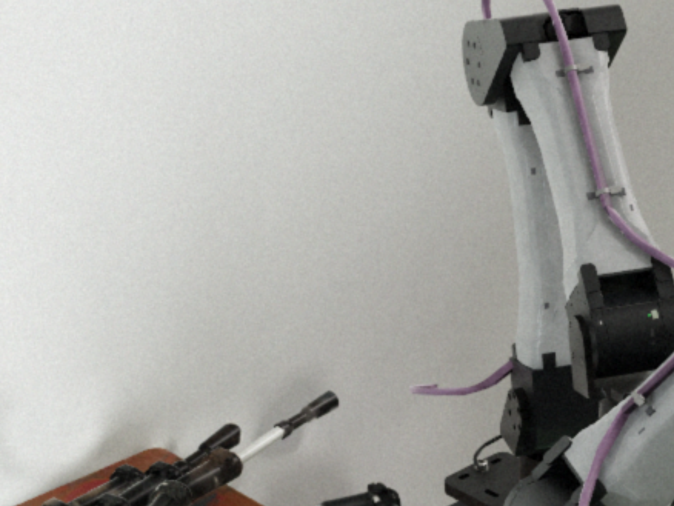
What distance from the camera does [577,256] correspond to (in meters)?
2.065

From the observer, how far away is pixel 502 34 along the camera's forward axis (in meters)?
2.119

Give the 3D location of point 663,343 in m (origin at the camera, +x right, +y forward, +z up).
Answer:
(0.224, 2.051, -0.062)

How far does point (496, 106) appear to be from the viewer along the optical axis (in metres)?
2.209

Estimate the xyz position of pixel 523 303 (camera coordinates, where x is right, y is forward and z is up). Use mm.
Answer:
(140, 2246, -38)

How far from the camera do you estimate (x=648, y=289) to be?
2.068 meters

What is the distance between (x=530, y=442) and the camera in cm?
225.0

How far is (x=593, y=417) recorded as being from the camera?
223.4 cm

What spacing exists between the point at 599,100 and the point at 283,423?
1.633 ft

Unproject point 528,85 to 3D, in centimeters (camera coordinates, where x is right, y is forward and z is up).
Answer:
(13.5, 212.5, 11.9)

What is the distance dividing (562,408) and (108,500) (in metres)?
0.381

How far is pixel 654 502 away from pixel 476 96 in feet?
1.641

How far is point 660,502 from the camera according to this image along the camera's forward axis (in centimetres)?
180.1

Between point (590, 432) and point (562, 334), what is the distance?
405mm

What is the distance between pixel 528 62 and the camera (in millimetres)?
2118

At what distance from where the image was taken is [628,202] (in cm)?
208.4
